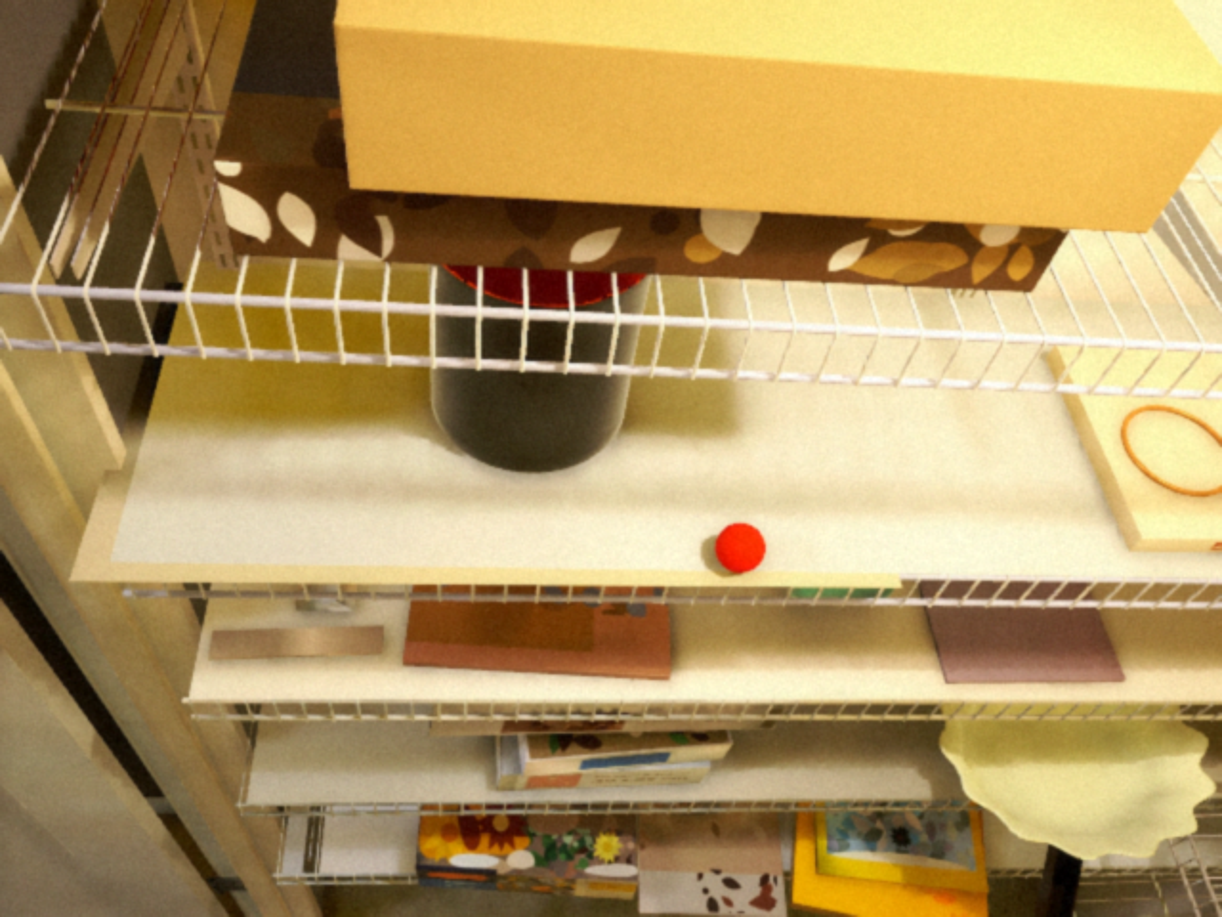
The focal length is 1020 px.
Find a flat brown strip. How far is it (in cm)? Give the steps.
Pixel: (268, 644)
Edge pixels: (210, 645), (383, 639)
Size in pixels = √((383 − 210)² + (645 − 639)²) = 173 px
Physical size ≈ 16.1 cm
Distance = focal length × physical size ÷ size in pixels = 1020 × 16.1 ÷ 173 = 94.9 cm
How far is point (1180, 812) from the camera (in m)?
1.217
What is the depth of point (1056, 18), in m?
0.516
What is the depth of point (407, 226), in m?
0.544
